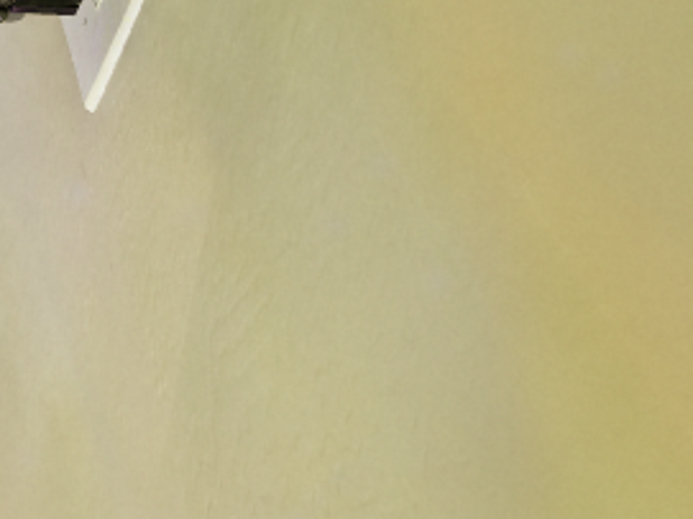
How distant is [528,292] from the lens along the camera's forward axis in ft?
1.66

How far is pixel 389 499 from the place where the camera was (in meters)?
0.60

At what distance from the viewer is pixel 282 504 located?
68.8cm

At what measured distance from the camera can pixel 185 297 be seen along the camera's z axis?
2.507ft

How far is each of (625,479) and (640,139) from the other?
108 millimetres

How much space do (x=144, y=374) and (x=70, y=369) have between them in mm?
129

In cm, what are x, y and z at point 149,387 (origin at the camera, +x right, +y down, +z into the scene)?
(-10.9, 7.1, 82.1)

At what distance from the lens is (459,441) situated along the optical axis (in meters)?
0.55

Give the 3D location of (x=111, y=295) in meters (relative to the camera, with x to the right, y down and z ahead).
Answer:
(-0.137, 0.021, 0.860)

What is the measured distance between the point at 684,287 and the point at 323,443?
0.808 ft

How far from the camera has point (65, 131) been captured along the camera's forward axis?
2.963 feet

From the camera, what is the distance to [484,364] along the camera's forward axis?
532 millimetres

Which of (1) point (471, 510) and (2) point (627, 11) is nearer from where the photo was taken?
(2) point (627, 11)

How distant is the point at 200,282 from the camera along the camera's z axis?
0.74m

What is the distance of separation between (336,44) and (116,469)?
375 millimetres

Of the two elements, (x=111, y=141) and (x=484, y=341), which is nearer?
(x=484, y=341)

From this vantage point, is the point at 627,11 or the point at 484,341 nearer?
the point at 627,11
